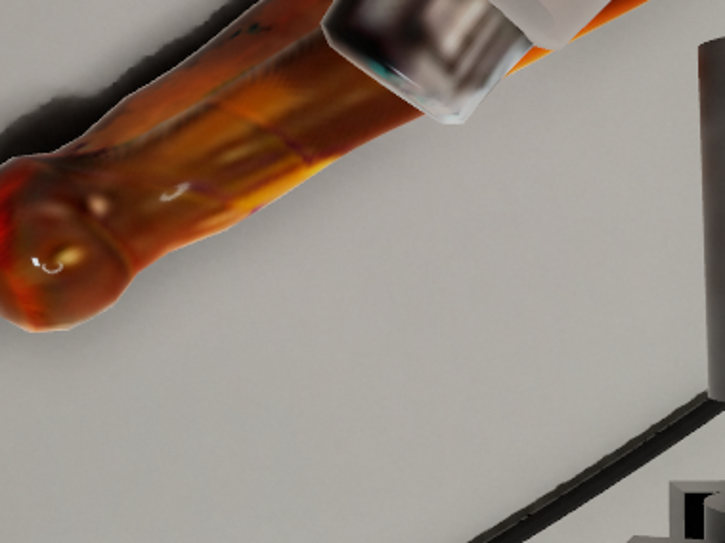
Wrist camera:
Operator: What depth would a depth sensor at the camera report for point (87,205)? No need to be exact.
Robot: 0.15 metres
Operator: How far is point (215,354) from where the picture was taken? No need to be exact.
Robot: 0.18 metres
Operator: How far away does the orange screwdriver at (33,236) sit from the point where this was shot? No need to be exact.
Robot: 0.15 metres
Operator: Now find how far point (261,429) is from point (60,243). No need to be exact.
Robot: 0.05 metres
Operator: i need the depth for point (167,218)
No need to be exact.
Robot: 0.15 metres
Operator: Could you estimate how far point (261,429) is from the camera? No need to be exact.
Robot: 0.18 metres
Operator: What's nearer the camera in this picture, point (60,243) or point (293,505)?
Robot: point (60,243)
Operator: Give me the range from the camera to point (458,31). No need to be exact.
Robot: 0.09 metres
